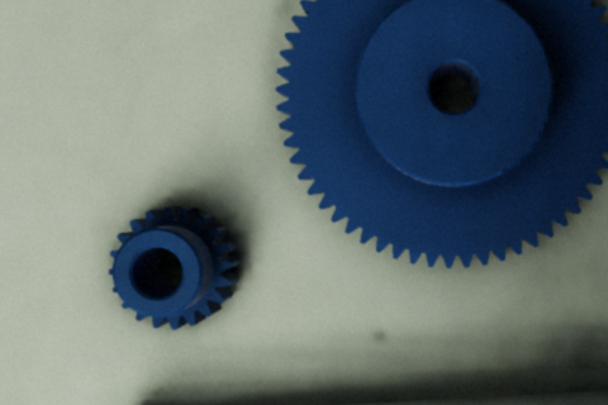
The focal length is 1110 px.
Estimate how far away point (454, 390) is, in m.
0.209
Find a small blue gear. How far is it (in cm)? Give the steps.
Pixel: (151, 299)
Edge pixels: (162, 209), (187, 323)
Apparent size = √((187 − 162)² + (323 − 209)²) = 117 px
Real size ≈ 2.1 cm
Depth = focal length × real size / apparent size = 1110 × 2.1 / 117 = 19.9 cm
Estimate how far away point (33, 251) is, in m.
0.207
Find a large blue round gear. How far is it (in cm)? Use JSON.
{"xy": [555, 130], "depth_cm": 19.8}
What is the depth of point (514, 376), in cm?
20.9
